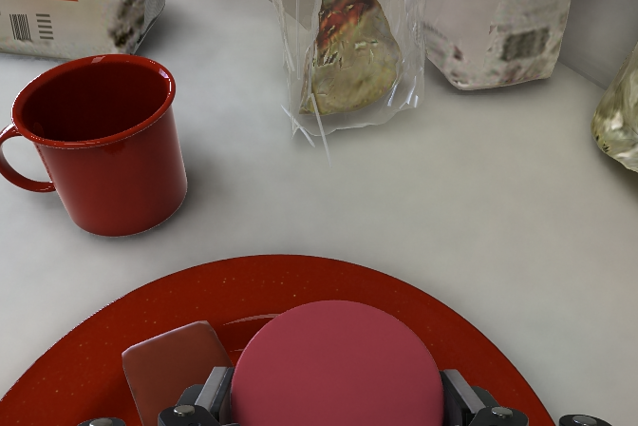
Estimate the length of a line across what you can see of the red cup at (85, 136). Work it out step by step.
Physical size ≈ 11.0 cm
Edge pixels: (76, 59), (97, 235)
Apparent size = √((97 − 76)² + (235 − 59)²) = 177 px
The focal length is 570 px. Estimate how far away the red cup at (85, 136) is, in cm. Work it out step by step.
Distance = focal length × physical size / apparent size = 570 × 11.0 / 177 = 35.4 cm
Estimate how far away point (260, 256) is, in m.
0.312
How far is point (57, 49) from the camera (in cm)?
49.9
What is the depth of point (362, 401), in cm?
17.0
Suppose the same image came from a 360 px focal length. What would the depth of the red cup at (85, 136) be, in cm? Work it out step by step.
Distance = focal length × physical size / apparent size = 360 × 11.0 / 177 = 22.4 cm
